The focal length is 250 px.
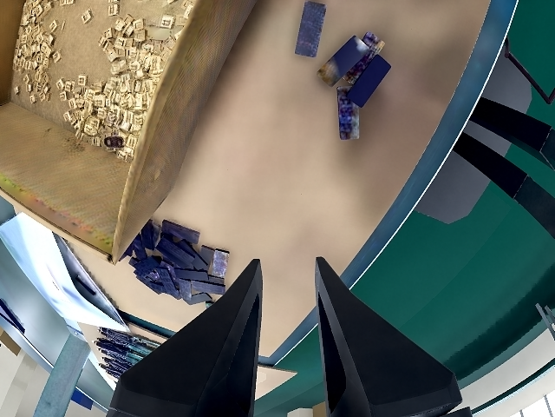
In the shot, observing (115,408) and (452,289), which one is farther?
(452,289)

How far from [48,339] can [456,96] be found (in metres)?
0.886

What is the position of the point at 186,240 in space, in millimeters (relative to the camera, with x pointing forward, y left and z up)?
(168, 63, -22)

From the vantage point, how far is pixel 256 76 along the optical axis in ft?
0.369

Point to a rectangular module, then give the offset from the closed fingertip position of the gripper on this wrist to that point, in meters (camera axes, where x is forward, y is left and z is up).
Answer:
[349, 112], offset (0.009, -0.031, 0.074)

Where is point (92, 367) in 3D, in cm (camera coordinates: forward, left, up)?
(46.7, 50.6, -43.3)

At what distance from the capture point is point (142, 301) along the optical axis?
221 millimetres

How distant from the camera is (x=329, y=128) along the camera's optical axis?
4.93 inches

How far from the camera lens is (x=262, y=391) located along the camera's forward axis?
0.356m

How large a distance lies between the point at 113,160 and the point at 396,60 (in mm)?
166

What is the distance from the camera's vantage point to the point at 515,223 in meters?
1.017

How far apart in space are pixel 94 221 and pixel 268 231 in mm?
104

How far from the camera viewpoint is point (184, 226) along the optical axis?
0.542 feet

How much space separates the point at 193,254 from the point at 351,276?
0.396ft

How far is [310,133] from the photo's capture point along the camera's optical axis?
0.418ft

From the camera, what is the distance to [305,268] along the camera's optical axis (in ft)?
0.592

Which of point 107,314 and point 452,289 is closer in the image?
point 107,314

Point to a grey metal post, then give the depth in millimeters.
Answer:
(70, 367), 278 millimeters

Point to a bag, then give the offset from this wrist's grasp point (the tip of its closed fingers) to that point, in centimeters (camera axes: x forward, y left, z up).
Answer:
(73, 300), offset (9.9, 23.5, -7.7)

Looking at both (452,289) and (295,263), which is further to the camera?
(452,289)
